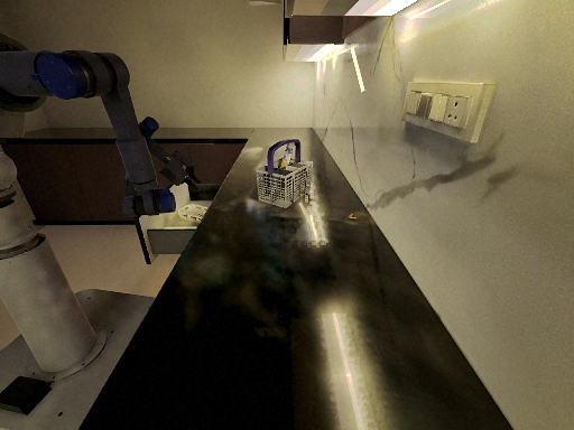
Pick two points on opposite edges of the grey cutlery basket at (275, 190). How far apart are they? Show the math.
True span ≈ 24.8 cm
Opposite edges: (284, 140), (284, 208)
Span in the image = 208 - 140 = 68 px
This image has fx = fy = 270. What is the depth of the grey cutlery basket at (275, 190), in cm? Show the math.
Distance from the camera = focal length · true span / span in the image = 270 · 24.8 / 68 = 98.5 cm
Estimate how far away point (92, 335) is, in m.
1.057
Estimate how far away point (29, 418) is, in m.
0.845
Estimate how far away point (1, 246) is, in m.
0.765
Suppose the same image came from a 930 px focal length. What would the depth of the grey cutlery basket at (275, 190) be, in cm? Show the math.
Distance from the camera = focal length · true span / span in the image = 930 · 24.8 / 68 = 339.2 cm
